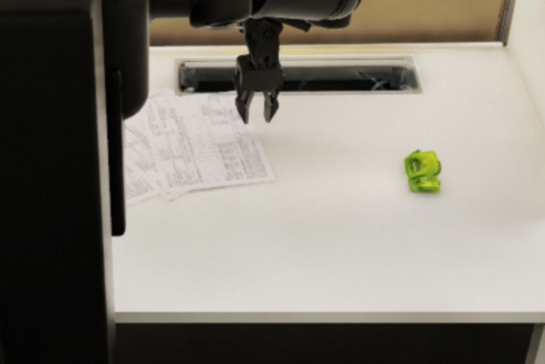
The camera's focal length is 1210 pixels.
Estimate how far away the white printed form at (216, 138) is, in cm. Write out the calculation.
Physical size ≈ 21.1 cm
Edges: (150, 146), (257, 134)
Size in the image = √((257 − 150)² + (146 − 134)²) = 108 px
Depth = focal length × physical size / size in the image = 1210 × 21.1 / 108 = 236.4 cm
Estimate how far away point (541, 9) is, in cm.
233.7
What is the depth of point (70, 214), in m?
1.507
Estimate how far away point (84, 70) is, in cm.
137.7
